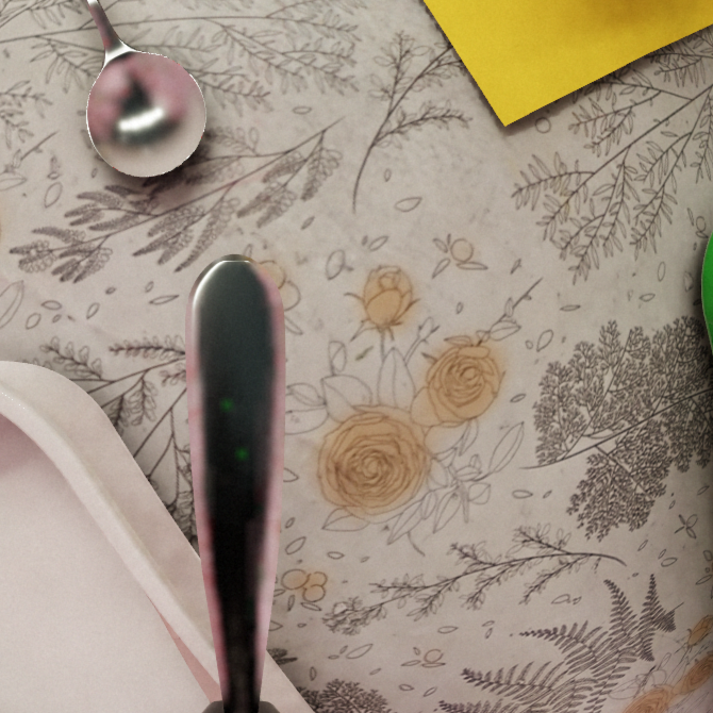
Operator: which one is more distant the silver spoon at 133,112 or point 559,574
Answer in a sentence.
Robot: Measured from the camera, the farther of the silver spoon at 133,112 and point 559,574 is point 559,574.
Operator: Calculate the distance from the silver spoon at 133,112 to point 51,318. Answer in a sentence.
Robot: Taking depth into account, the silver spoon at 133,112 and point 51,318 are 7.2 centimeters apart.
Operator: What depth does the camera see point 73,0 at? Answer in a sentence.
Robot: Point 73,0 sits 14.4 centimeters from the camera.
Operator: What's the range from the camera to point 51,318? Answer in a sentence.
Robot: The camera is separated from point 51,318 by 16.1 centimeters.
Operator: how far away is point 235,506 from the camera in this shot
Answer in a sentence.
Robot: Looking through the camera, point 235,506 is about 7.2 centimeters away.
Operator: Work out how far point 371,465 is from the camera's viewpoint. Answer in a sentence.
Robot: From where the picture was taken, point 371,465 is about 18.9 centimeters away.
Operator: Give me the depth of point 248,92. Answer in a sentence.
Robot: From where the picture was taken, point 248,92 is about 16.1 centimeters away.
